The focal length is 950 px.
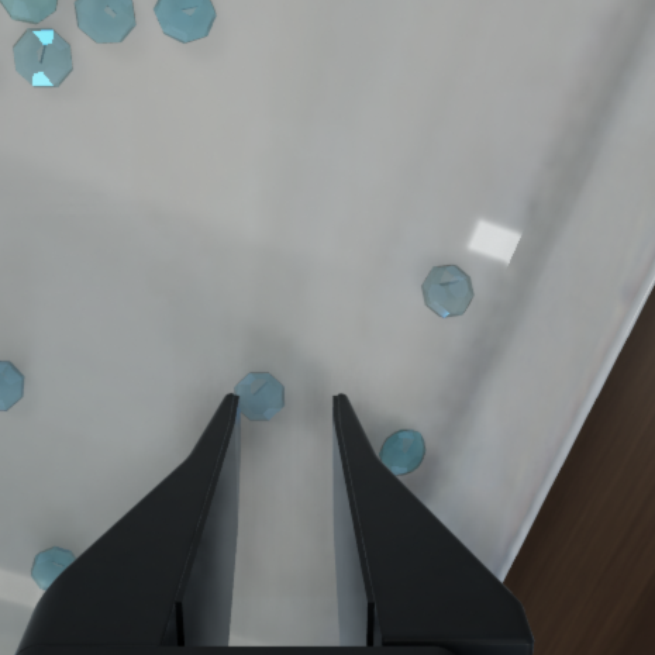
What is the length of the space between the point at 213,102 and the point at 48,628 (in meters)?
0.102

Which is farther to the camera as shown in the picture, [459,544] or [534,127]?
[534,127]

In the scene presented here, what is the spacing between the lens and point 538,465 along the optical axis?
18.1 cm

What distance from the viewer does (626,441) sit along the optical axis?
0.217 metres

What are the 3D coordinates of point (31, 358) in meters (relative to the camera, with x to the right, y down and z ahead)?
(-0.063, 0.007, 0.202)

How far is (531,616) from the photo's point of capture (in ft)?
0.767

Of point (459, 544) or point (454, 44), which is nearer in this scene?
point (459, 544)

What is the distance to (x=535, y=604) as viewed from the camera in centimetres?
23.3

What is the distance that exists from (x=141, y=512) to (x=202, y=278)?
0.058 meters

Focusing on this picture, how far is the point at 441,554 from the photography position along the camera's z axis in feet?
0.477

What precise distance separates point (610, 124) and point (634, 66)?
0.037 feet

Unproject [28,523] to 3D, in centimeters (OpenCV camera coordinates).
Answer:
(-6.8, 4.5, 21.7)

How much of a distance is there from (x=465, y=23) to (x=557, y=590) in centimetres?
13.5

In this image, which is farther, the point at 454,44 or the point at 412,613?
the point at 454,44

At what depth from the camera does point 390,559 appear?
0.472 feet

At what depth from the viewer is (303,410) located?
20.8 cm

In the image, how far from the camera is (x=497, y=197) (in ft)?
0.629
